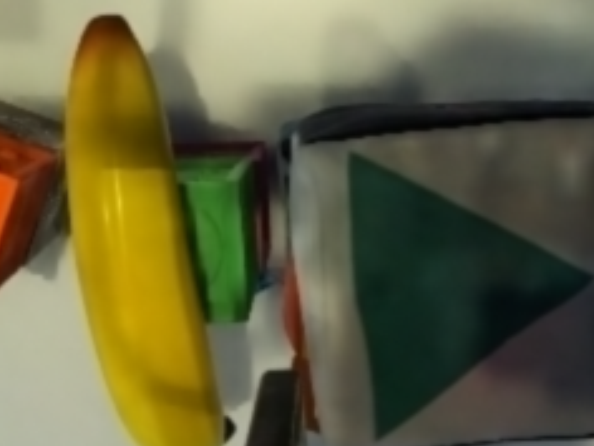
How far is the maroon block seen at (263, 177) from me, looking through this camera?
43 cm or so.

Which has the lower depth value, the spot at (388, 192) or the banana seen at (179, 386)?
Should be the spot at (388, 192).

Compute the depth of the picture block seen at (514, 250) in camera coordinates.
I'd say 20 cm.

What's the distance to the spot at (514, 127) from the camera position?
Somewhere near 19 cm.

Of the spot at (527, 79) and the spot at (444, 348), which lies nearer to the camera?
I'd say the spot at (444, 348).

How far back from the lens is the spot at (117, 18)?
I'd estimate 31 cm.

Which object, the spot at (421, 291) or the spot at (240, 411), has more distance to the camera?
The spot at (240, 411) is further.

